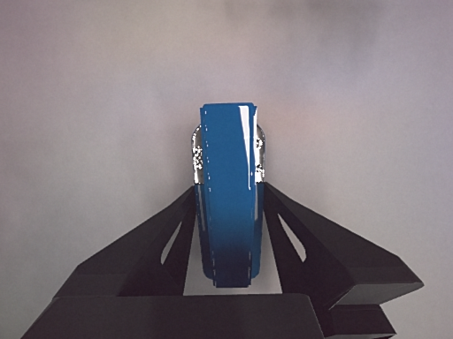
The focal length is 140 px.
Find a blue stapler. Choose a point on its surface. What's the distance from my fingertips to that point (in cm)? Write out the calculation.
Where the fingertips would meet: pixel (229, 190), depth: about 11.5 cm
Blue stapler: pixel (235, 132), depth: about 6.0 cm
Forward = object depth - fingertip depth = 6.0 - 11.5 = -5.5 cm
Right of the fingertips: about 0.2 cm
Down from the fingertips: about -3.3 cm
Distance = sqrt(forward^2 + right^2 + down^2) = sqrt((-5.5)^2 + 0.2^2 + (-3.3)^2) = 6.4 cm
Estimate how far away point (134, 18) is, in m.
0.12
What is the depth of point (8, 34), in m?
0.12
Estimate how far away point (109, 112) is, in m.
0.13
